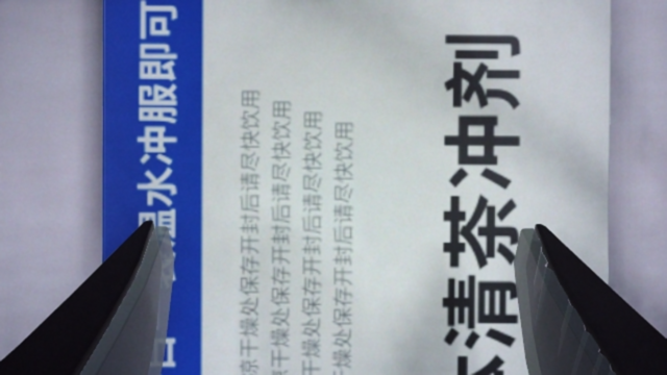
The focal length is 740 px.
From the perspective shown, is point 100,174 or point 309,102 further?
point 100,174

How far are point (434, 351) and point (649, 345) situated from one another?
0.187 feet

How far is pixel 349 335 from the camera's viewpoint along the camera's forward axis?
5.64 inches

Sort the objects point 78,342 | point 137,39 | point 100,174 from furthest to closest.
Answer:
point 100,174, point 137,39, point 78,342

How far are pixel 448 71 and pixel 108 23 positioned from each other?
0.066 metres

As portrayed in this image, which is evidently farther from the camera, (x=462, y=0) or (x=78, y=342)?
(x=462, y=0)

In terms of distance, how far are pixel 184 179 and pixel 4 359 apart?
0.196 feet

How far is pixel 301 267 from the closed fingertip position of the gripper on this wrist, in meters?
0.024

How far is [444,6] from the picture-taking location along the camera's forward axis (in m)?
0.142

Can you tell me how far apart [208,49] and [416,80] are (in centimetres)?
4.0

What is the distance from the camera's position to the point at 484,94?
14.3 centimetres

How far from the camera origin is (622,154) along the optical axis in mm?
165

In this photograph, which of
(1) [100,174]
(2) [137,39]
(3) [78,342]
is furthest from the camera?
(1) [100,174]

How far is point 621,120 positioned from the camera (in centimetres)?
16.4

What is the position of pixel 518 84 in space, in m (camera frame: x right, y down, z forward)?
(0.036, -0.020, 0.143)

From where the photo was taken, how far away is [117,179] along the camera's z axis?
0.143 metres

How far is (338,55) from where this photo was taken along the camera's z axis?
0.467ft

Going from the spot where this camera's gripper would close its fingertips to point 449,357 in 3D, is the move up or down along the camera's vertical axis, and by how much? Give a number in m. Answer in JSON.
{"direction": "down", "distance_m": 0.023}

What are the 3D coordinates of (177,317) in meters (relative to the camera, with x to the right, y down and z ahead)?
(-0.030, 0.025, 0.143)

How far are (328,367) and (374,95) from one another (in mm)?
53

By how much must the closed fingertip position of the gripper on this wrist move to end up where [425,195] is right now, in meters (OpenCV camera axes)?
(0.016, -0.008, 0.022)

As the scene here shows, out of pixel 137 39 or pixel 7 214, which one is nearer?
pixel 137 39

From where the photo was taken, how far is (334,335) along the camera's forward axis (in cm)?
14.3

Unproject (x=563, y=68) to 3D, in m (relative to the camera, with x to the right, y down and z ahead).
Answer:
(0.044, -0.023, 0.143)

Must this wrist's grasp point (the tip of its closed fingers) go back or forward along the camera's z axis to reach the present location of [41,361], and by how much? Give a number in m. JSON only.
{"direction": "back", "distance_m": 0.033}

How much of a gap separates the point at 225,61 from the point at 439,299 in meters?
0.062

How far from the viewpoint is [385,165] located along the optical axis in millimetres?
143
